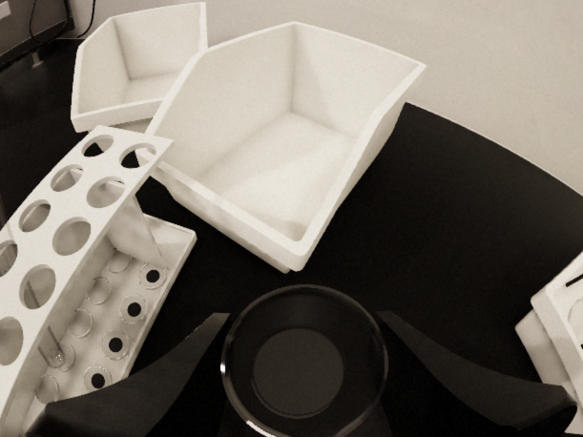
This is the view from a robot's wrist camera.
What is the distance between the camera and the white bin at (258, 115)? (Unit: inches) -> 12.2 inches.
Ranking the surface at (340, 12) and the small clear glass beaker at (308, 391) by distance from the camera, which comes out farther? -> The surface at (340, 12).
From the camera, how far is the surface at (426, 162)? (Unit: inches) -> 13.1 inches.
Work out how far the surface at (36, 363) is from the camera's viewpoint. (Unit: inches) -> 5.2 inches.
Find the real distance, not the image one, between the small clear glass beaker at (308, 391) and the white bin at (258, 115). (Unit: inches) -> 10.7 inches.
